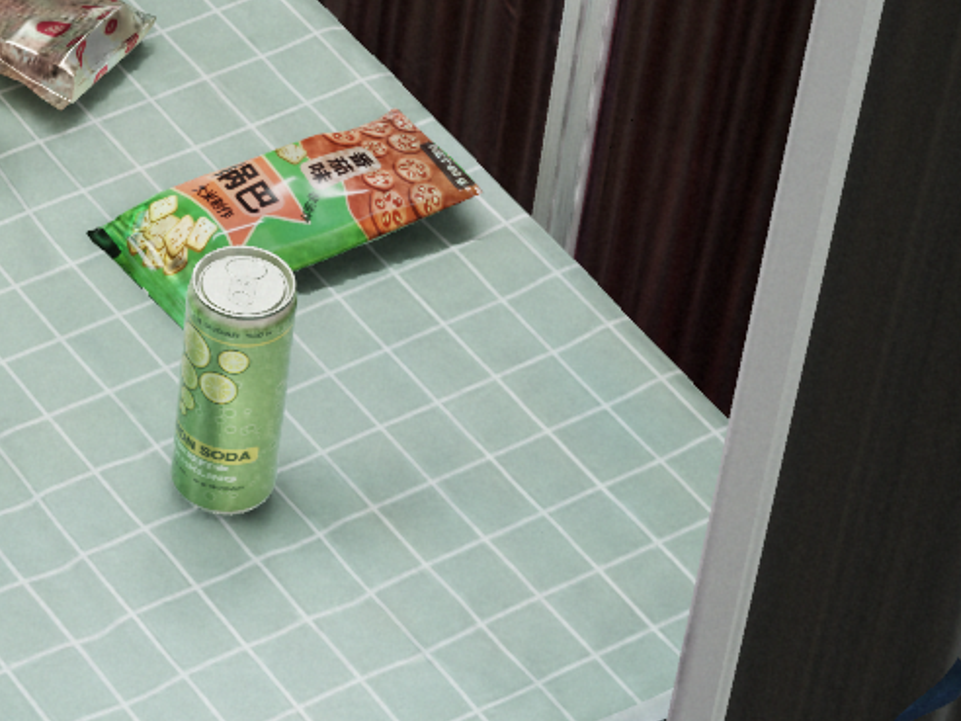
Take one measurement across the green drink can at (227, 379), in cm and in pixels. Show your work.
Real size ≈ 5.6 cm
Edge pixels: (179, 375), (286, 385)
Size in pixels = sqrt((286 - 179)^2 + (385 - 375)^2) = 107 px
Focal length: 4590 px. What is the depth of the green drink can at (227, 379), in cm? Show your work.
Depth = focal length * real size / size in pixels = 4590 * 5.6 / 107 = 240.2 cm
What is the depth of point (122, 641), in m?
2.36
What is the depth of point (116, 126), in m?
2.66
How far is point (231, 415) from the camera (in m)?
2.38
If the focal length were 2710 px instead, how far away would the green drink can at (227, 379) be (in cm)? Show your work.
Depth = focal length * real size / size in pixels = 2710 * 5.6 / 107 = 141.8 cm
